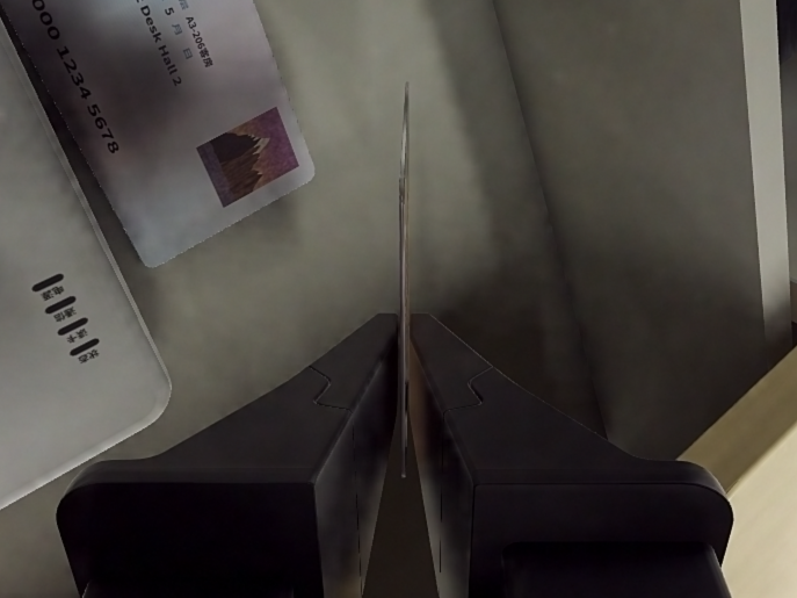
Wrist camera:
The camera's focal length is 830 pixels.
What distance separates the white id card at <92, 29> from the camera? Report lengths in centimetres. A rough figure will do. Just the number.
19
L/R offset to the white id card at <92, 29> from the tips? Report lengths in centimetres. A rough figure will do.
left: 7
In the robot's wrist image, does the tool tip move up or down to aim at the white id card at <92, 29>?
up
